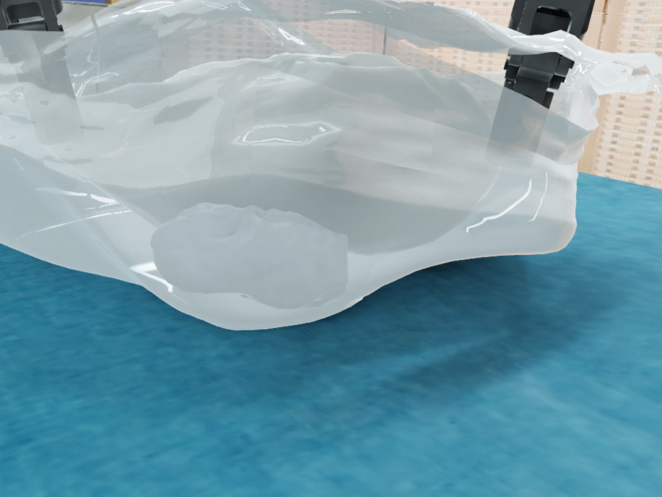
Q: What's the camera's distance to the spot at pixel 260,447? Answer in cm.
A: Approximately 19.7 centimetres.
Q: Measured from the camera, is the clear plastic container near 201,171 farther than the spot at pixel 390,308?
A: No.
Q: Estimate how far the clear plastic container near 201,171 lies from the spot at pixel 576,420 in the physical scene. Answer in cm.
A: 15.1 centimetres
